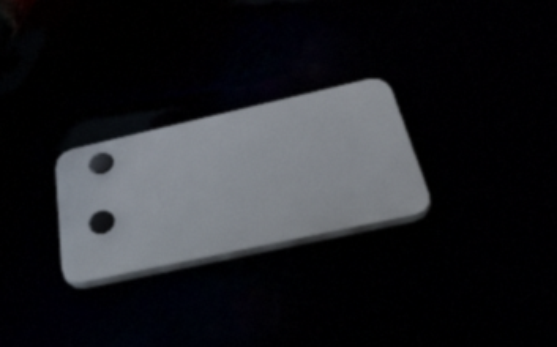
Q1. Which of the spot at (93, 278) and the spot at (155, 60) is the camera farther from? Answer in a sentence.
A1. Comparing the spot at (155, 60) and the spot at (93, 278), the more distant object is the spot at (155, 60).

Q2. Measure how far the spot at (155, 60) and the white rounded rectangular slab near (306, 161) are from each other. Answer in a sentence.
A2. The distance from the spot at (155, 60) to the white rounded rectangular slab near (306, 161) is 108 mm.

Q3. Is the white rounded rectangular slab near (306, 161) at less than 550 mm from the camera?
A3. yes

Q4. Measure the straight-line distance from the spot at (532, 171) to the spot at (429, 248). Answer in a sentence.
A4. The straight-line distance between the spot at (532, 171) and the spot at (429, 248) is 63 mm.

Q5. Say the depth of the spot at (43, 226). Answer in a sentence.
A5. The scene depth at the spot at (43, 226) is 325 mm.

